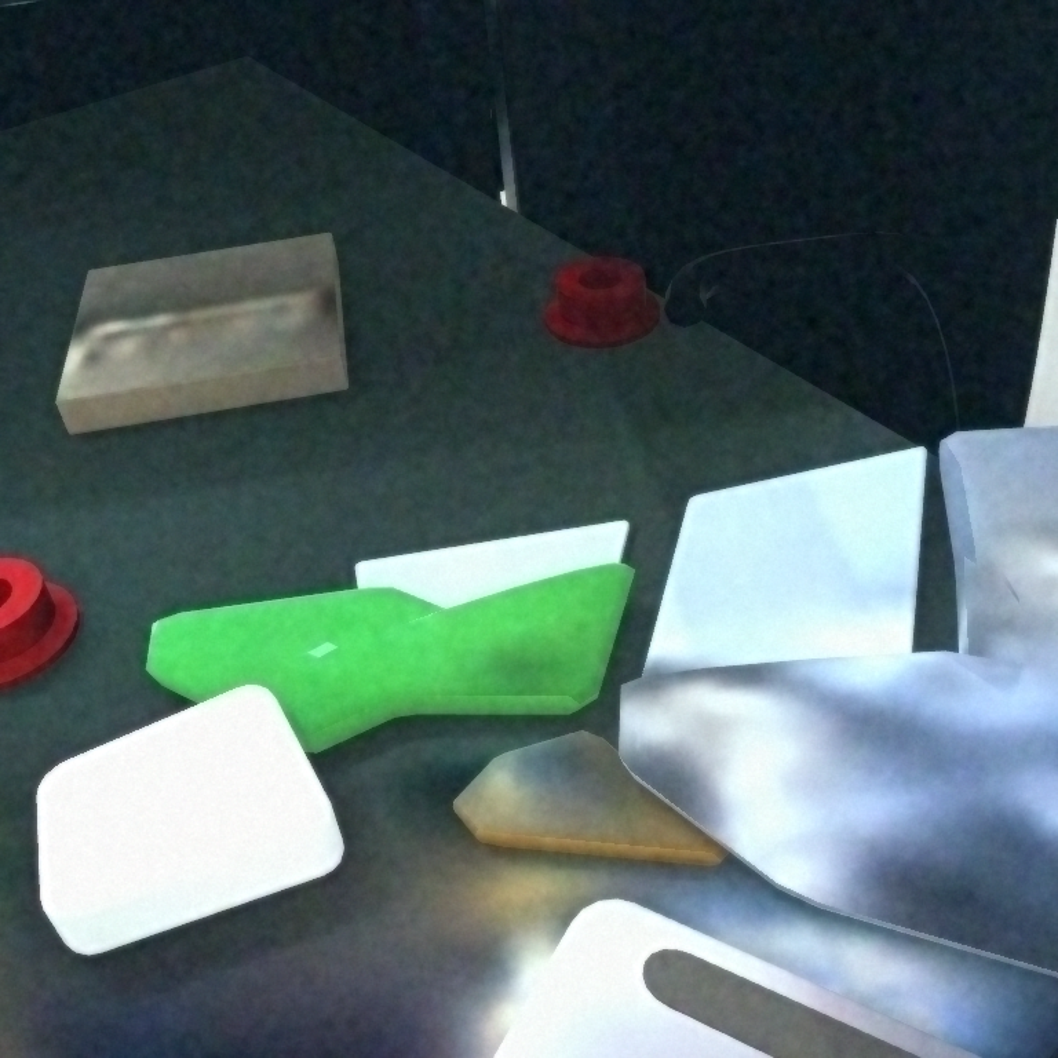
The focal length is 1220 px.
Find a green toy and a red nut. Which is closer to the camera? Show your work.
Green toy: pixel (531, 637), depth ~ 24.8 cm
Red nut: pixel (610, 289), depth ~ 34.8 cm
Depths: 24.8 < 34.8
Closer to the camera: green toy
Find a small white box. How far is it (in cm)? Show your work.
Position in the image: (227, 759)
Edges: (38, 865), (313, 770)
Apparent size = sqrt((313 - 38)**2 + (865 - 770)**2) = 291 px
Actual size ~ 4.9 cm
Depth = focal length * actual size / apparent size = 1220 * 4.9 / 291 = 20.5 cm
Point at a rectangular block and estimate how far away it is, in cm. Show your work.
Position in the image: (205, 354)
Edges: (67, 354), (341, 309)
Apparent size = sqrt((341 - 67)**2 + (354 - 309)**2) = 278 px
Actual size ~ 7.9 cm
Depth = focal length * actual size / apparent size = 1220 * 7.9 / 278 = 34.7 cm
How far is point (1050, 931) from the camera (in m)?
0.19
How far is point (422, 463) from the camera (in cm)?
31.6
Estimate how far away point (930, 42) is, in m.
0.32
